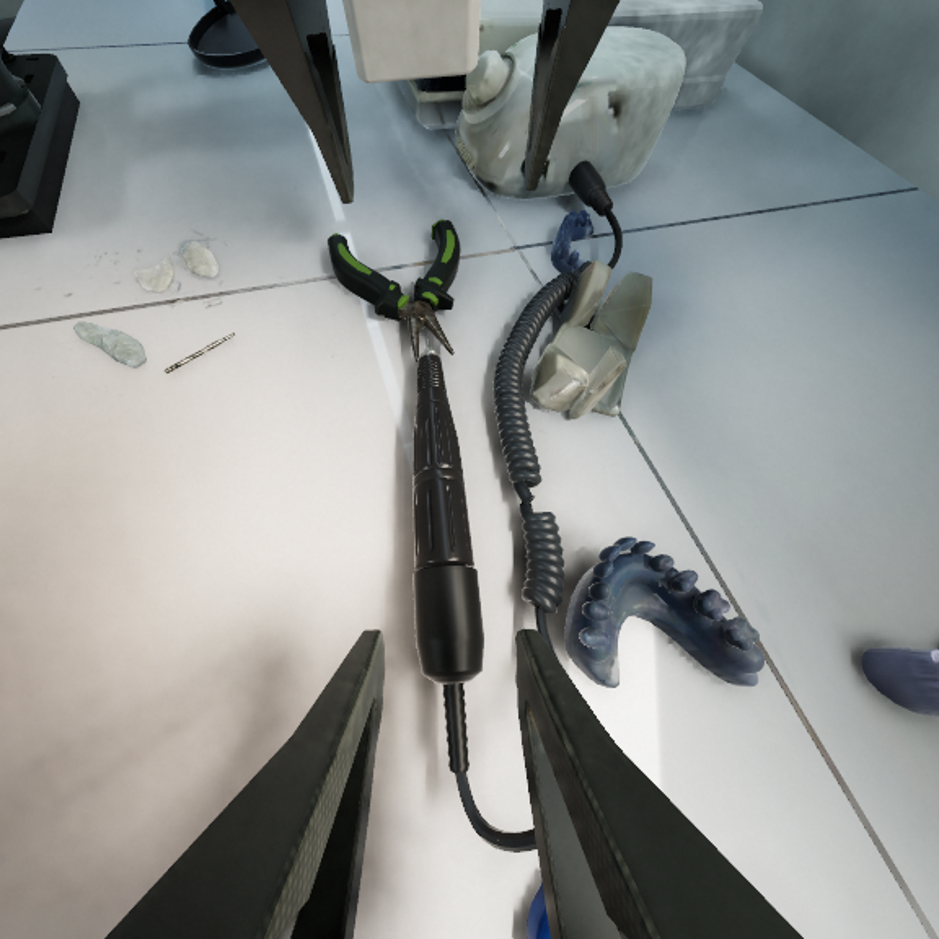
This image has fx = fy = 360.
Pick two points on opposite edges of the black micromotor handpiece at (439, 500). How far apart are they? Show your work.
Real span ~ 17.1 cm
Edge pixels: (429, 347), (459, 772)
Span in the image = sqrt((459 - 429)**2 + (772 - 347)**2) = 426 px
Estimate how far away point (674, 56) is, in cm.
24.2
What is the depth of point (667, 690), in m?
0.140
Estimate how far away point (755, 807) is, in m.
0.126
